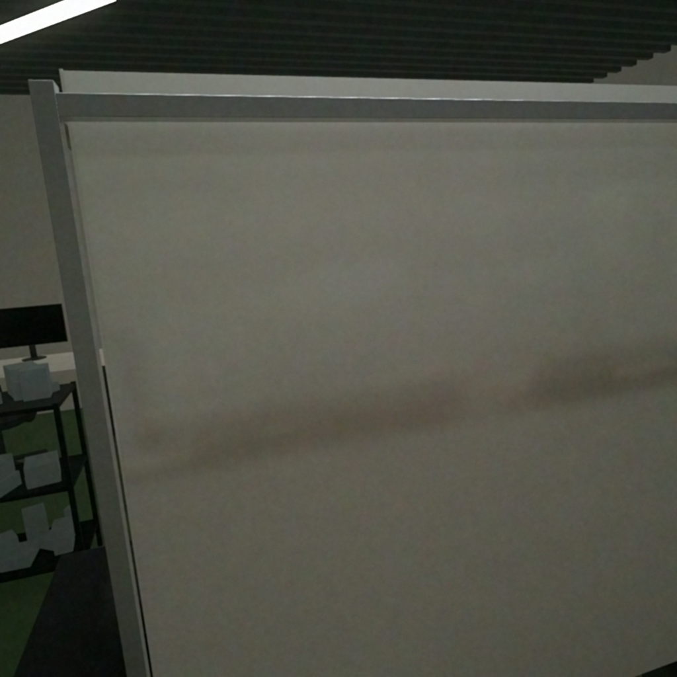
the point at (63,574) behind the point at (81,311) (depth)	1.10 m
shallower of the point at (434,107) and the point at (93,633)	the point at (434,107)
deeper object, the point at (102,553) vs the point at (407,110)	the point at (102,553)
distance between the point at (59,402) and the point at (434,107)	2.21 m
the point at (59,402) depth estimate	2.36 m
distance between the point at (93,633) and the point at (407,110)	1.67 m
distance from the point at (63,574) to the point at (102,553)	0.15 m
